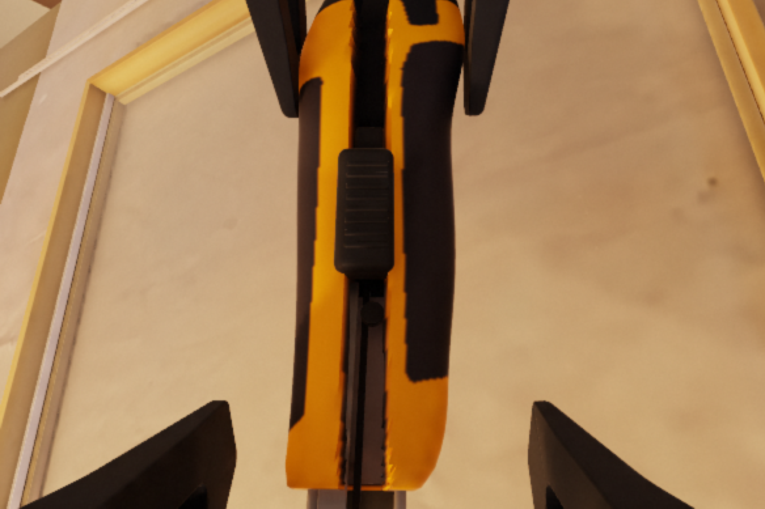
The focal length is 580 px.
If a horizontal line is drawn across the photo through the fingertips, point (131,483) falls below it.
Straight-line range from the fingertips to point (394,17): 9.6 centimetres.
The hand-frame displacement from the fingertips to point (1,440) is 25.6 centimetres to the left, 18.5 centimetres down and 20.0 centimetres forward.
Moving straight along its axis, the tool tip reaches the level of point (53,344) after 25.8 centimetres.
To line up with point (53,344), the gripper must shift left.
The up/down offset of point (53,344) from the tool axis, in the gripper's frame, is 15.3 centimetres down.
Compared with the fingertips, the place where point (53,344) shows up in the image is higher.
